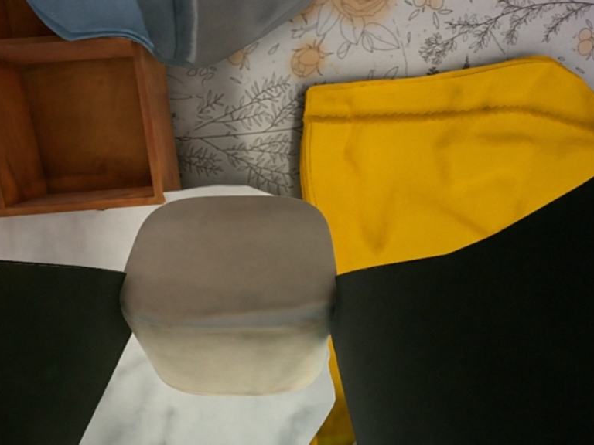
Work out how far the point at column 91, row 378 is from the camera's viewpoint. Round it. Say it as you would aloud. Seven centimetres.
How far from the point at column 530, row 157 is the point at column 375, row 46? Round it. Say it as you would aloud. Twelve centimetres.
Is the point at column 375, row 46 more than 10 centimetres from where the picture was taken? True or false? True.
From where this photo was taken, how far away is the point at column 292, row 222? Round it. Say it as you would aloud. Ten centimetres.
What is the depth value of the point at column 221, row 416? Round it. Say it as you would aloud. Twenty-seven centimetres.
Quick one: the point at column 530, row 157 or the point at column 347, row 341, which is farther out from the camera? The point at column 530, row 157.
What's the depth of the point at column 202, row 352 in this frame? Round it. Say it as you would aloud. Eight centimetres.
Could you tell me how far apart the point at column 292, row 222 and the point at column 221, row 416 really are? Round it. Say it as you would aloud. Twenty-three centimetres.
